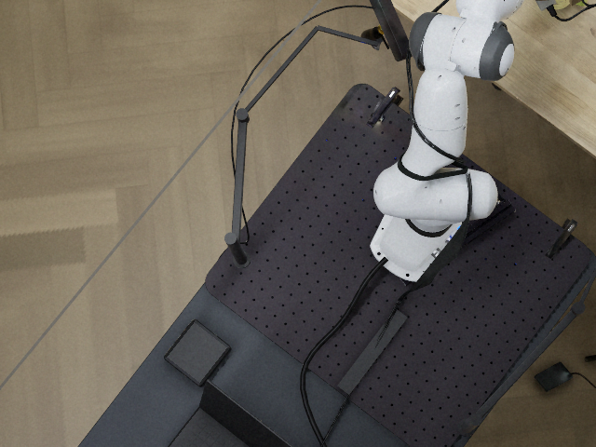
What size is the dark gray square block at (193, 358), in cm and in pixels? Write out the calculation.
True span ≈ 11.6 cm
Opposite edges: (182, 373), (214, 332)
Apparent span = √((214 - 182)² + (373 - 332)²) = 52 px
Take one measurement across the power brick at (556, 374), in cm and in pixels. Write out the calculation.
True span ≈ 8.2 cm
Opposite edges: (539, 384), (567, 369)
Apparent span = √((567 - 539)² + (384 - 369)²) = 32 px
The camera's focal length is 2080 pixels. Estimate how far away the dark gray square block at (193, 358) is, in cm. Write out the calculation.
Depth = focal length · true span / apparent span = 2080 · 11.6 / 52 = 464.0 cm
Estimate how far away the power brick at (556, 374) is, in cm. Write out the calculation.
Depth = focal length · true span / apparent span = 2080 · 8.2 / 32 = 533.0 cm
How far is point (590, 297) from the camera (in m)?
5.473
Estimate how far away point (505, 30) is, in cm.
416.2
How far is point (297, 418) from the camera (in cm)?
465.8
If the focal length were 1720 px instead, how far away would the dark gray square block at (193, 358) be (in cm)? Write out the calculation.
Depth = focal length · true span / apparent span = 1720 · 11.6 / 52 = 383.7 cm
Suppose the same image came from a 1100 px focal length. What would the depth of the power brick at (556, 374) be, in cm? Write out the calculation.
Depth = focal length · true span / apparent span = 1100 · 8.2 / 32 = 281.9 cm
